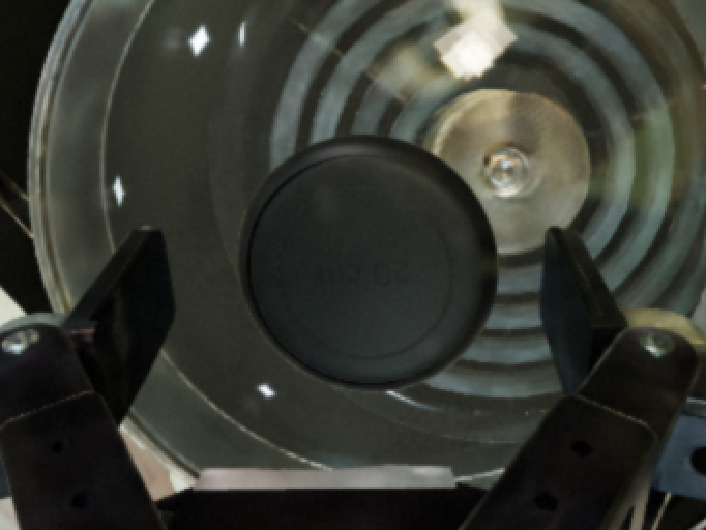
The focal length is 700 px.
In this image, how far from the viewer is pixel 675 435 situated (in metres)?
0.099

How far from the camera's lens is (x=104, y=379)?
0.387 feet

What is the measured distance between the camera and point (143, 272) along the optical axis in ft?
0.442

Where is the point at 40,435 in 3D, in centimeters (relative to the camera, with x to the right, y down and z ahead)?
(-3.5, 1.9, 8.3)

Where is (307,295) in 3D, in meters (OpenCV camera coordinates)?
(-0.009, 0.005, 0.141)

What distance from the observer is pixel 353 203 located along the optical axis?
0.135m

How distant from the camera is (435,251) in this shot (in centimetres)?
13.5

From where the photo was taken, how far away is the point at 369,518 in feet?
0.266

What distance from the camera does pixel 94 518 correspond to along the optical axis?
0.240 feet

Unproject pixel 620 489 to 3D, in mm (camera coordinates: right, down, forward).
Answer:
(28, 23, 74)

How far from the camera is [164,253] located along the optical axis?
14.7 centimetres

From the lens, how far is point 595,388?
0.093 meters
